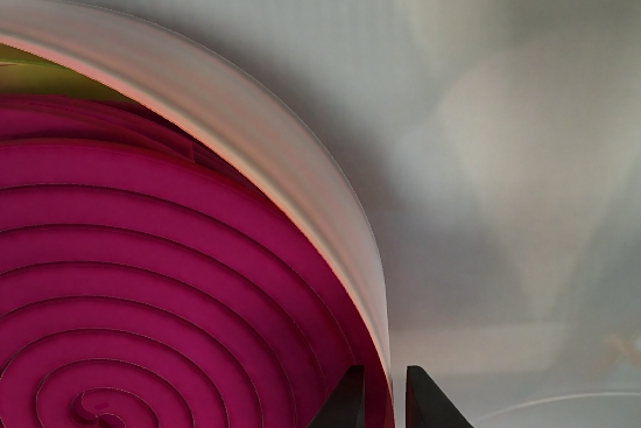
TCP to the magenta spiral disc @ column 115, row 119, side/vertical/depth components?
To touch the magenta spiral disc @ column 115, row 119, the robot must shift its gripper 0.051 m to the left, 0.056 m up and 0.011 m forward.
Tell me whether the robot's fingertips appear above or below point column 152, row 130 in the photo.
In the photo, the robot's fingertips are below point column 152, row 130.
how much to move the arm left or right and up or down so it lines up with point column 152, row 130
Aiming the tool tip at point column 152, row 130 without moving forward requires 0.045 m to the left and 0.053 m up.
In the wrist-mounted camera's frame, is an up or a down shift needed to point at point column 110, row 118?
For pointing at point column 110, row 118, the required shift in the wrist image is up.
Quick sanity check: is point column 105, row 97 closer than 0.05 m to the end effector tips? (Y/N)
N.
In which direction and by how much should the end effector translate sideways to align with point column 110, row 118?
To line the gripper up with point column 110, row 118, it needs to move 0.052 m to the left.
